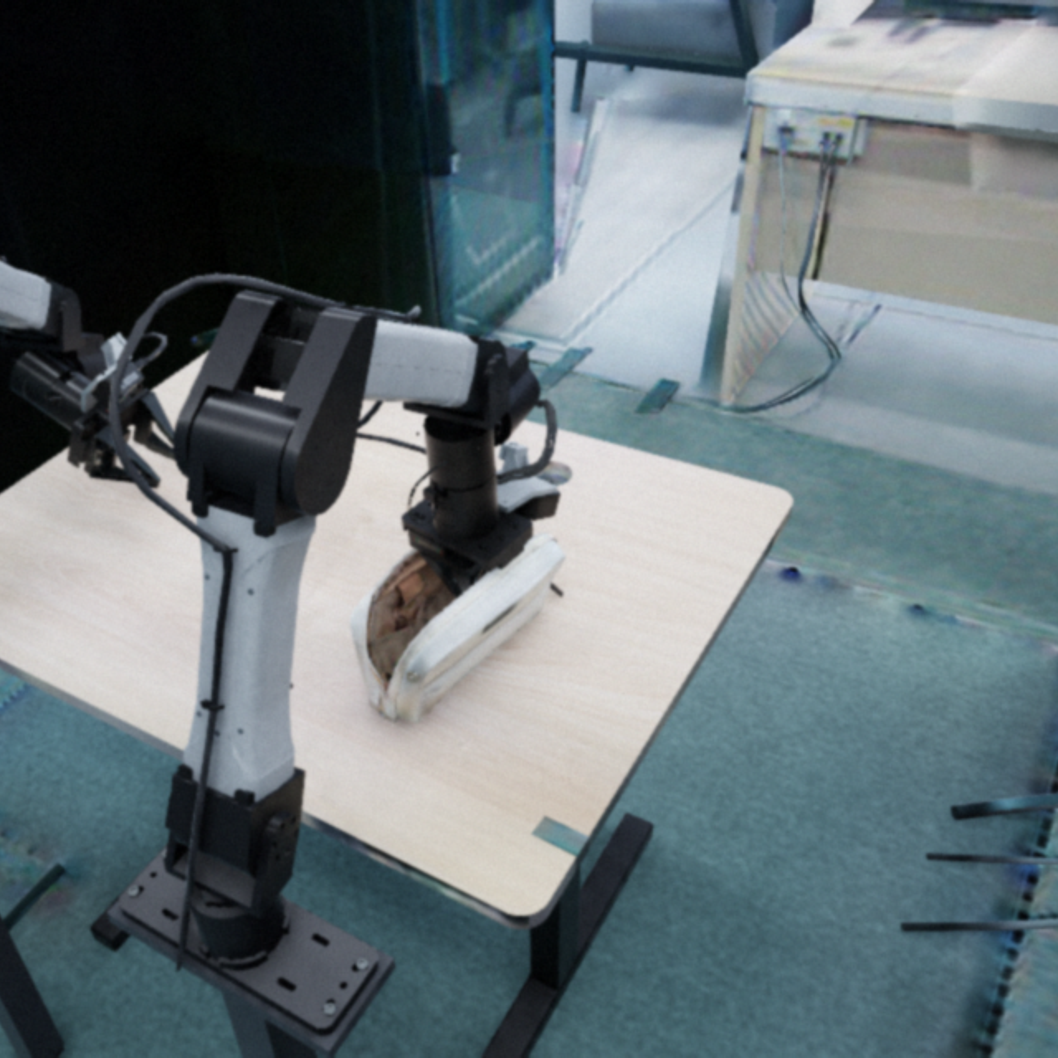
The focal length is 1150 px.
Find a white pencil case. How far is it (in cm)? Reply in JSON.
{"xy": [437, 635], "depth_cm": 94.4}
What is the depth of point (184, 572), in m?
1.20
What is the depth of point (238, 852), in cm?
75.2
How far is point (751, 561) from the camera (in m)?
1.14
